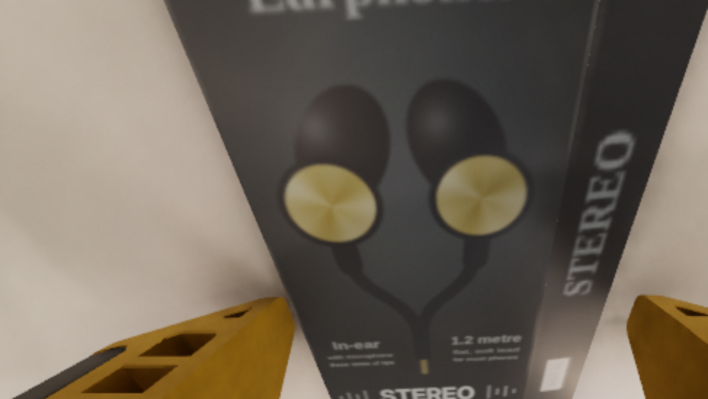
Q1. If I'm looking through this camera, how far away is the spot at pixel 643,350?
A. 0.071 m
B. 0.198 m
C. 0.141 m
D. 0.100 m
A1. A. 0.071 m

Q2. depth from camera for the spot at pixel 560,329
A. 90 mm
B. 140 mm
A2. A. 90 mm

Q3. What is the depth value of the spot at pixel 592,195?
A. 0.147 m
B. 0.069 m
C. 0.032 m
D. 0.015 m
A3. B. 0.069 m

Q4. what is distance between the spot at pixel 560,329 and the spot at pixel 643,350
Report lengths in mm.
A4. 22 mm.

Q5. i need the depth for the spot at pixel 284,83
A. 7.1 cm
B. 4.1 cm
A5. A. 7.1 cm

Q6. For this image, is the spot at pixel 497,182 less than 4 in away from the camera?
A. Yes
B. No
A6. A. Yes

